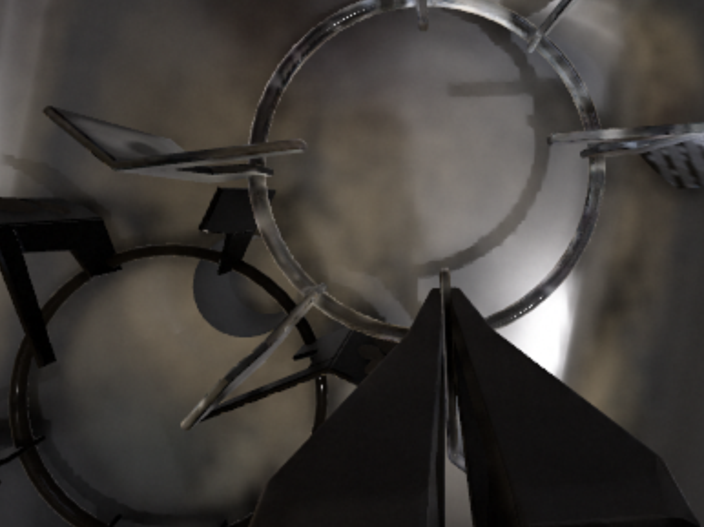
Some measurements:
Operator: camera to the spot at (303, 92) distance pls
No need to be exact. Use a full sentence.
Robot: The distance from the camera to the spot at (303, 92) is 18 centimetres.
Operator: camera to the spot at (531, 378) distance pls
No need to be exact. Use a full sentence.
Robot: The distance from the camera to the spot at (531, 378) is 6 centimetres.
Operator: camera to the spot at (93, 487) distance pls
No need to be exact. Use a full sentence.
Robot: The distance from the camera to the spot at (93, 487) is 25 centimetres.
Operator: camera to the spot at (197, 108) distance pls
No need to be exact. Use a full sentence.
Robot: The distance from the camera to the spot at (197, 108) is 20 centimetres.
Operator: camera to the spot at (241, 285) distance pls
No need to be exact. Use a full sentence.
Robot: The distance from the camera to the spot at (241, 285) is 25 centimetres.
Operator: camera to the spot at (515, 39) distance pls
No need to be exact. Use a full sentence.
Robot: The distance from the camera to the spot at (515, 39) is 14 centimetres.
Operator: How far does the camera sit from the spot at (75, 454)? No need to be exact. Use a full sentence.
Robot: The spot at (75, 454) has a depth from the camera of 25 centimetres.
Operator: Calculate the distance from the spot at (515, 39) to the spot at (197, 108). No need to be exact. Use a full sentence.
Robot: Between the spot at (515, 39) and the spot at (197, 108), the distance is 17 centimetres.
